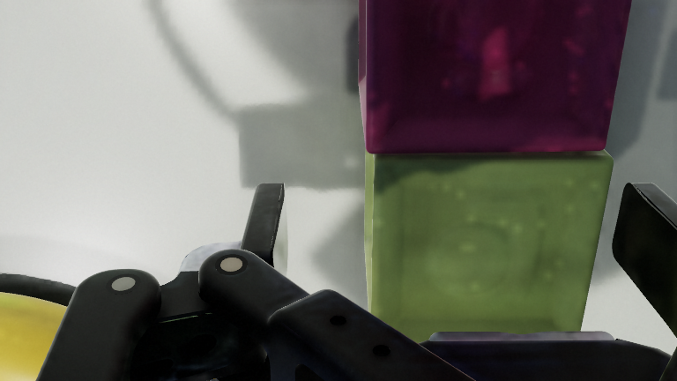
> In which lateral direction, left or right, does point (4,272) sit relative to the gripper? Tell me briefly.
From what I can see, left.
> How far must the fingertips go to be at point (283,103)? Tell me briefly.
It measures 5.6 cm.
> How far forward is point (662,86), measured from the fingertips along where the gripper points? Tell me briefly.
Something like 2.6 cm.
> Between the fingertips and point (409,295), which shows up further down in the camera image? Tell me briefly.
Point (409,295) is further down in the camera image.
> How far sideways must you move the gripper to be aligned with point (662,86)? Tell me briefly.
Just about 6.9 cm to the right.
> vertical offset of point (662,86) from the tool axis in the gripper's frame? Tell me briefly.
2.3 cm up in the wrist view.
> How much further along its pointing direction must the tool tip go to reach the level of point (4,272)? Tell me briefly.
Looks like 3.0 cm.
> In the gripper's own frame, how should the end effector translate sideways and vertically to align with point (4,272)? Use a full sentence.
The gripper should go 14.3 cm to the left and 4.3 cm down.
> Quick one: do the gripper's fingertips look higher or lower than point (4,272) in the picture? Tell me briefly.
In the picture, the gripper's fingertips appear higher than point (4,272).
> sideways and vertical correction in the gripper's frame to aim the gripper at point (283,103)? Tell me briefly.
It's 4.5 cm to the left and 1.8 cm up.
